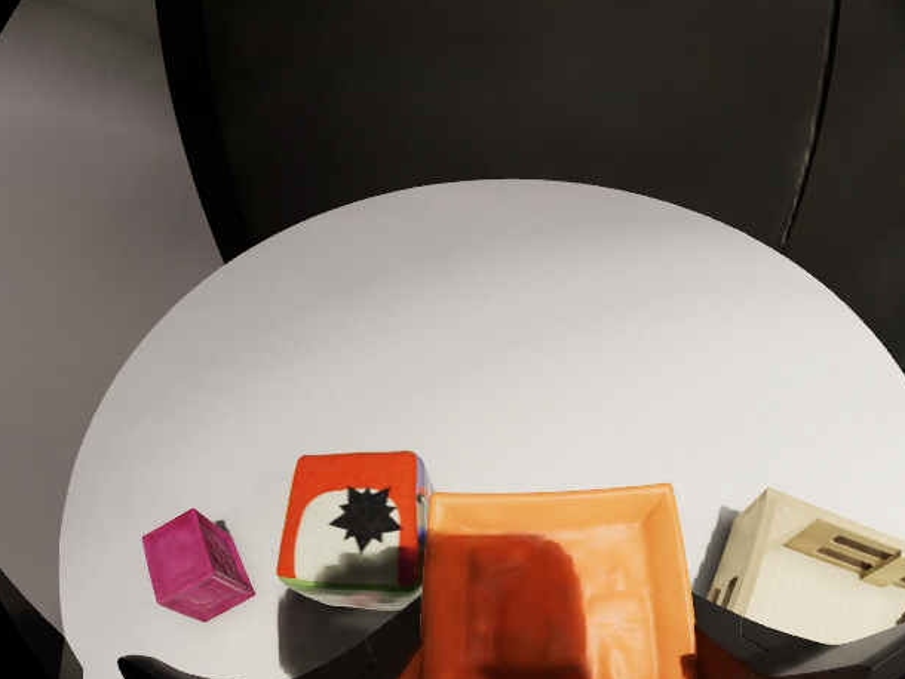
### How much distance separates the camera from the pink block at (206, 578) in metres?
~0.152 m

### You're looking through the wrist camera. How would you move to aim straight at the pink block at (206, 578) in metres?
left: 0.185 m; down: 0.079 m

